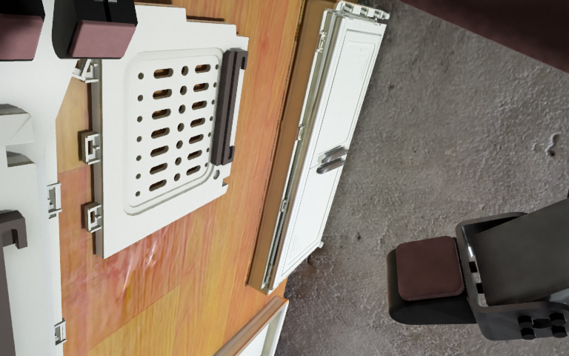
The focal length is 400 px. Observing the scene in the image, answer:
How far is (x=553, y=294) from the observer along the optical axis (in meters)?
0.114

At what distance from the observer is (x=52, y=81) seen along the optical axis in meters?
0.218

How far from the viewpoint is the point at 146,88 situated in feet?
1.076

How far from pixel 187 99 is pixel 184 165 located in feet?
0.230

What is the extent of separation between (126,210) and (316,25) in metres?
0.328

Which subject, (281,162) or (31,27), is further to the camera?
(281,162)

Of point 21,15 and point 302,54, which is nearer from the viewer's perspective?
point 21,15

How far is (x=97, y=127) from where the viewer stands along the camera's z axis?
304 millimetres

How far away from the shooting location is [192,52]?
0.357m

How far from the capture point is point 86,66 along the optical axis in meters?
0.236

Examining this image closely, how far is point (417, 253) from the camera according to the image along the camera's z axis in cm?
14.0

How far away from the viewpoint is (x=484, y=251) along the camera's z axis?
0.442ft

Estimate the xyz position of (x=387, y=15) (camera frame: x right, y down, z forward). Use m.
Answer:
(0.171, -0.271, 0.665)

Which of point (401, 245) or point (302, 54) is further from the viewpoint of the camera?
point (302, 54)

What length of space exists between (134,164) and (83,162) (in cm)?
4.7

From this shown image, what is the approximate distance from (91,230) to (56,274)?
0.052 m

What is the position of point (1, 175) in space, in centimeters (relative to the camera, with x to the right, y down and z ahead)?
(-14.4, -0.1, 20.3)
